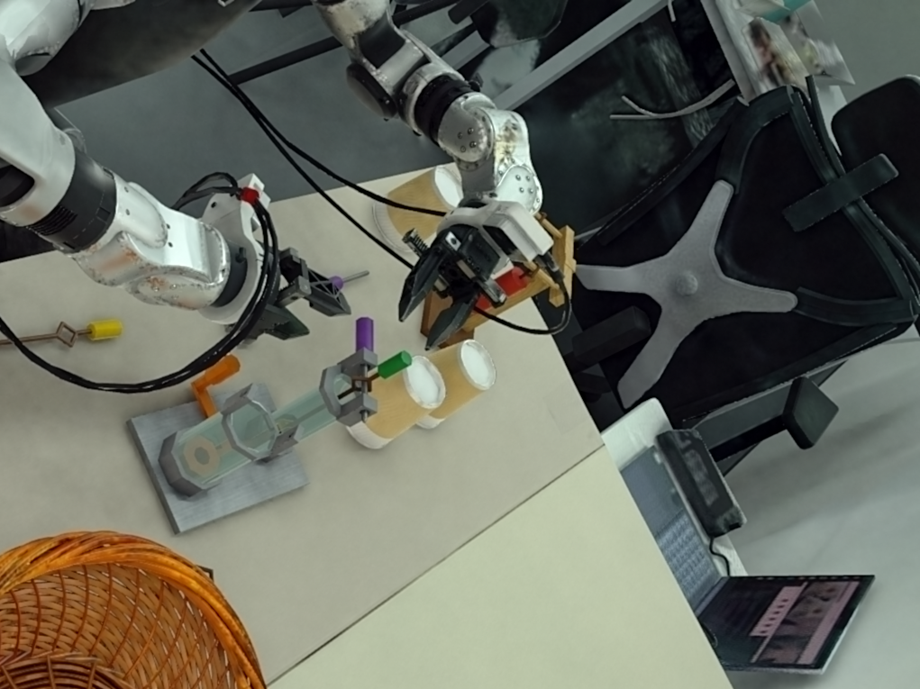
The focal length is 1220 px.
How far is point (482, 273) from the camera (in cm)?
101.3
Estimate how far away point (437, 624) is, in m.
1.16
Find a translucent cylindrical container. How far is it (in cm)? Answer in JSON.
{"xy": [219, 463], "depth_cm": 95.1}
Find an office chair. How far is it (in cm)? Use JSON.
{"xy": [750, 255], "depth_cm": 219.6}
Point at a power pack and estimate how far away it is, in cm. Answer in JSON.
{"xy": [686, 449], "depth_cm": 199.3}
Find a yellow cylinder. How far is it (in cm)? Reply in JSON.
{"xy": [102, 329], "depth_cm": 98.5}
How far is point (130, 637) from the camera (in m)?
0.87
